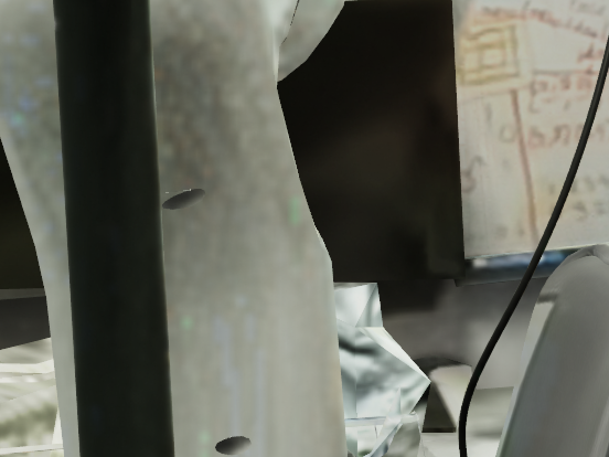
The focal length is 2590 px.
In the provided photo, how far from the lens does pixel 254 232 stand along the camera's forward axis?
0.938 metres

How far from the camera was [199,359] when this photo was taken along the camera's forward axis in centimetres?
94.2

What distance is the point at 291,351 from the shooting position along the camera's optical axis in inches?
37.70

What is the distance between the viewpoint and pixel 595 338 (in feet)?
7.948

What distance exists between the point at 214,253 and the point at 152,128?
20.2 cm

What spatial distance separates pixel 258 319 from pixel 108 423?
21.8cm

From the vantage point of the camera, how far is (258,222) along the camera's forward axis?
938mm

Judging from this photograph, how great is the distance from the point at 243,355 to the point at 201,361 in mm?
16

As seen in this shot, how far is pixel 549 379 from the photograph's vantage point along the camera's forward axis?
2520 millimetres

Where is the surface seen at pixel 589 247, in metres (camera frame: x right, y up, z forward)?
(0.286, -0.020, 2.600)

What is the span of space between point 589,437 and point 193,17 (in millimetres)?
1526

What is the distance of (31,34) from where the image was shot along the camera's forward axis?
86.4 centimetres

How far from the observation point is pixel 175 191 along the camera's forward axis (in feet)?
3.009

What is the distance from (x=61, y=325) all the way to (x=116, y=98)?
0.836 ft

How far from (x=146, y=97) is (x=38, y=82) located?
14.9cm

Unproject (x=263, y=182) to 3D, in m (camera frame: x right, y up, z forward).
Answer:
(-0.015, 0.016, 0.934)

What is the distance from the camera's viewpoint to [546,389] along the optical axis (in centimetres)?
252.3

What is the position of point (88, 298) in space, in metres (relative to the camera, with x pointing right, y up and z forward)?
(-0.061, -0.020, 0.732)
